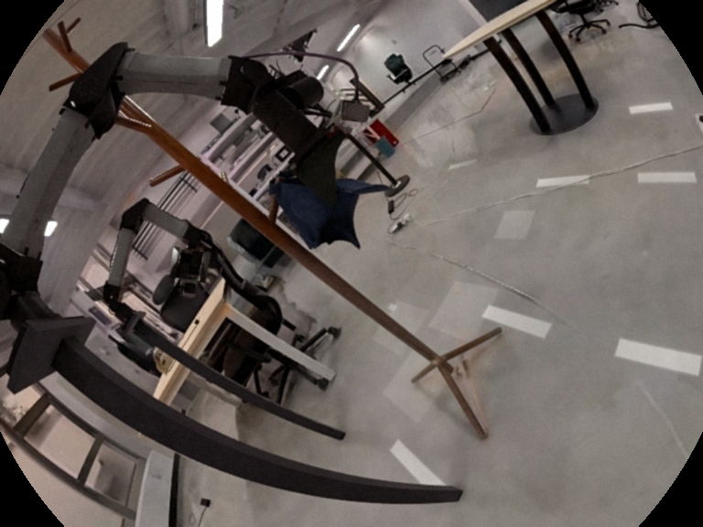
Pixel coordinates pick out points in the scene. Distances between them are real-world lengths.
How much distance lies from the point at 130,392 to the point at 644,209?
1.430m

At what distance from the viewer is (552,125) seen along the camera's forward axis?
3.981 feet

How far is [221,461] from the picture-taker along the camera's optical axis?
0.845ft

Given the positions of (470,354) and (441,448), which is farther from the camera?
(470,354)

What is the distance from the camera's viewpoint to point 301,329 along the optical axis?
2089 millimetres

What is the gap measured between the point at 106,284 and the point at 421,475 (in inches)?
47.40

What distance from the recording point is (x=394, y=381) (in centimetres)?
106.7

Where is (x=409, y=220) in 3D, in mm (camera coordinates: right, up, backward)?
(423, 316, -1906)

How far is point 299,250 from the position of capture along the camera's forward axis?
0.522m

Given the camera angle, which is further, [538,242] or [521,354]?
[538,242]

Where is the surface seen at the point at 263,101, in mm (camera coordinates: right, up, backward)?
(-135, 248, -342)

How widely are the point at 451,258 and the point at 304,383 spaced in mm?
1148

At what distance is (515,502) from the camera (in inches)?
16.15

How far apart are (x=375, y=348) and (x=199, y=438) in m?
1.120

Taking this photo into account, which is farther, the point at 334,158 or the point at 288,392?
the point at 288,392

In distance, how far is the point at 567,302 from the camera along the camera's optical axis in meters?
0.685

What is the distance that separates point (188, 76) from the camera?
0.274 m
